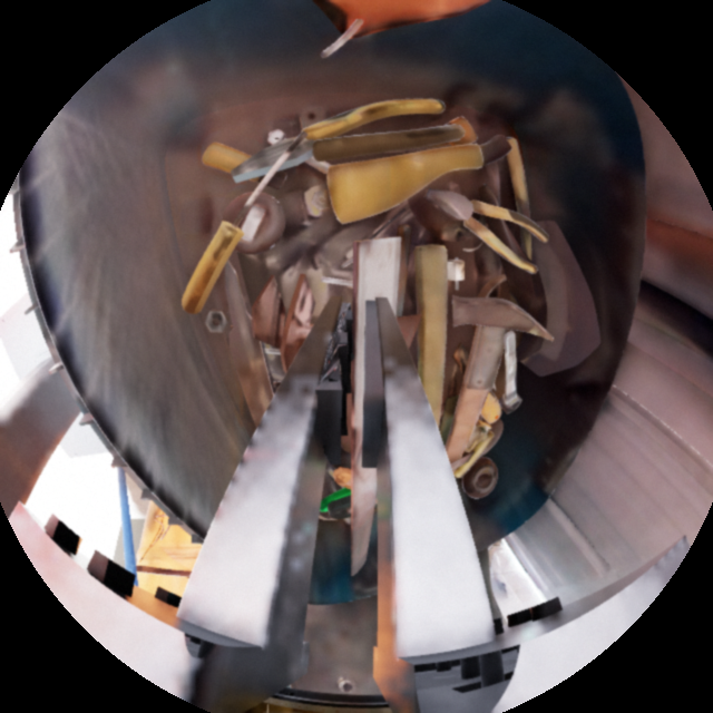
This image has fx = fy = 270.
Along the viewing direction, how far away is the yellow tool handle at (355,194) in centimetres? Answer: 15.6
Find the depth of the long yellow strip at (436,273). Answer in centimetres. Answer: 20.8
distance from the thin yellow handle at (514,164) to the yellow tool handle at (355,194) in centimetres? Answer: 17.6
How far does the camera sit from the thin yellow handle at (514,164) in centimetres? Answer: 17.9
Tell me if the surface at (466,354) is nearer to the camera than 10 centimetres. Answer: No
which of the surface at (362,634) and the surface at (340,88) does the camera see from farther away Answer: surface at (362,634)
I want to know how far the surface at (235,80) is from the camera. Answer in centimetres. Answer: 9.7
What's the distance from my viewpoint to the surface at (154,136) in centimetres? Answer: 10.0
